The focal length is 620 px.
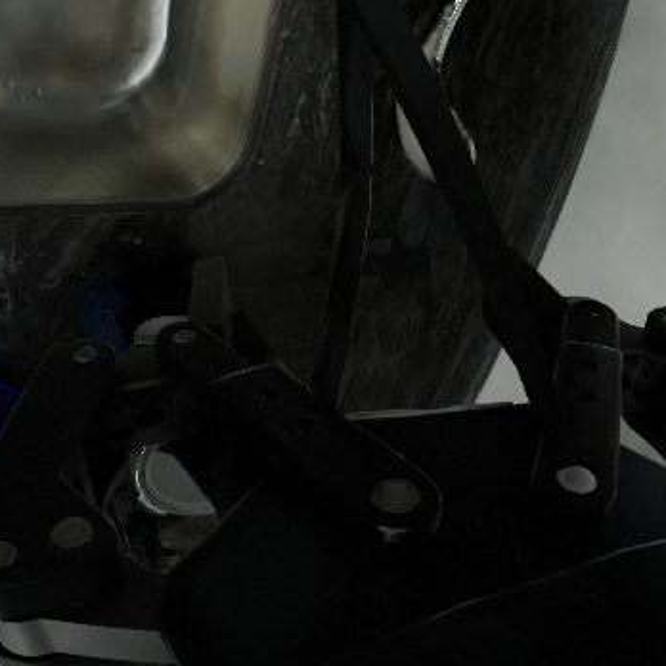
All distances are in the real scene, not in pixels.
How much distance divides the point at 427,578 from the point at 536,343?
34mm

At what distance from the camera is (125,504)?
0.44 m

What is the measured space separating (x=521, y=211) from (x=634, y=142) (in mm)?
73

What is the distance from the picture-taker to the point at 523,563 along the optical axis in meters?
0.07

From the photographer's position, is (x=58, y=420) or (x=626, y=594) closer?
(x=626, y=594)

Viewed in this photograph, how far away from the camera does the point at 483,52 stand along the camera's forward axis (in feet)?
1.06

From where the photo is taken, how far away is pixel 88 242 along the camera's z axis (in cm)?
29.1

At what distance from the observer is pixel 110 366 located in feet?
0.35

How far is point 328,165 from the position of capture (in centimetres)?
34.6

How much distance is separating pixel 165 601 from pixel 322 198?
30.9 cm

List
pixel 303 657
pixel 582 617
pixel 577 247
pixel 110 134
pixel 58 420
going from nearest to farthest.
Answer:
pixel 582 617, pixel 303 657, pixel 58 420, pixel 577 247, pixel 110 134

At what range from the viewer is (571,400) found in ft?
0.31

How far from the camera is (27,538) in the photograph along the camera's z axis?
0.07 metres

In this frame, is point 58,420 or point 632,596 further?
point 58,420

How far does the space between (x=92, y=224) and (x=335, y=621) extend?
0.864ft

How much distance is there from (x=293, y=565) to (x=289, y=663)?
0.01m

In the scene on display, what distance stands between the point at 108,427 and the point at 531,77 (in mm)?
282

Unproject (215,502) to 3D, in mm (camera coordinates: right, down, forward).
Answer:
(-21, 32, 111)

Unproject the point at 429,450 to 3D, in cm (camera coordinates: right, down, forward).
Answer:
(1.5, 1.8, 9.4)

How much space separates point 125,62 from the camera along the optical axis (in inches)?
14.90

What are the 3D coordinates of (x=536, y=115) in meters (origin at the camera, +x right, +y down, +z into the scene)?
(0.111, -0.108, 0.303)

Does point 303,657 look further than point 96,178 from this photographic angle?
No

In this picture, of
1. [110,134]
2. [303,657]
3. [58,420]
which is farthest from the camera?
[110,134]
